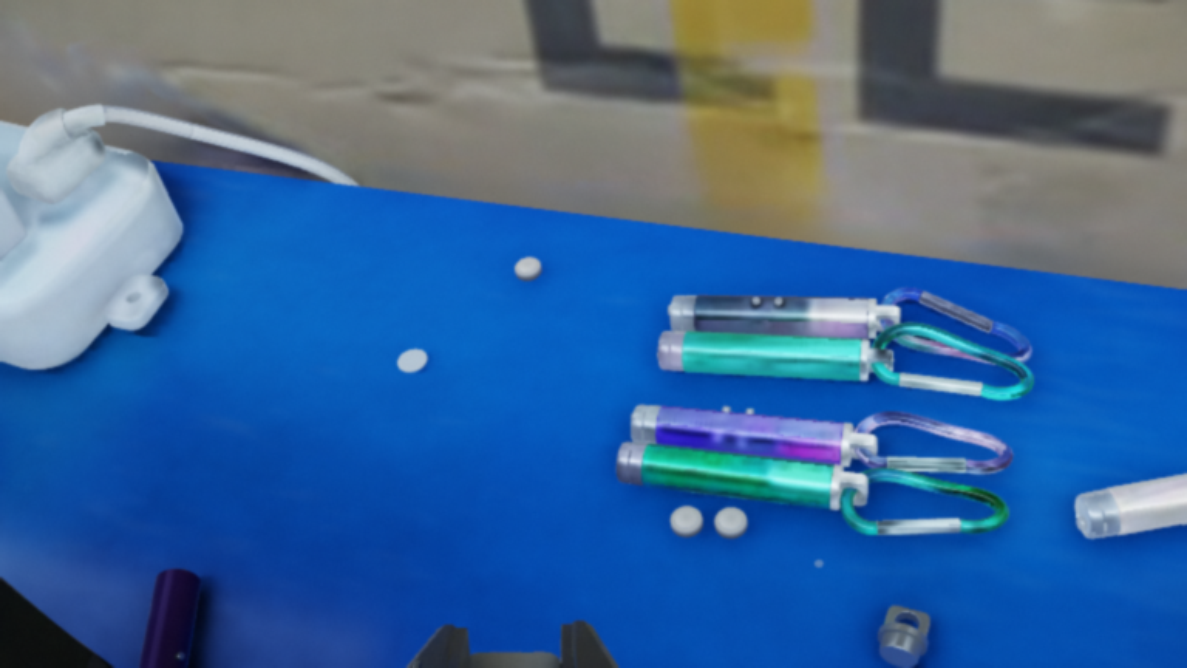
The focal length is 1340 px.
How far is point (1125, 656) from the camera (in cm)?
33.7
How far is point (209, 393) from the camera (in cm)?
44.8
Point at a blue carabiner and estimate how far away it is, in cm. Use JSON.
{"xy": [932, 299], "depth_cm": 41.9}
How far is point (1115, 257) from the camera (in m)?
0.433
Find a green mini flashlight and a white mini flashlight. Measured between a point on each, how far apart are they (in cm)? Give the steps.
Green mini flashlight: at (725, 480), depth ≈ 37.9 cm
White mini flashlight: at (1121, 512), depth ≈ 35.2 cm
Difference in the image plane ≈ 10.1 cm
Depth difference = 37.9 − 35.2 = 2.7 cm
Distance = √(difference in the image plane² + depth difference²) = √(10.1² + 2.7²) = 10.5 cm
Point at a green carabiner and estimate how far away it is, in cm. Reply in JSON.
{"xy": [891, 376], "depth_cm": 40.3}
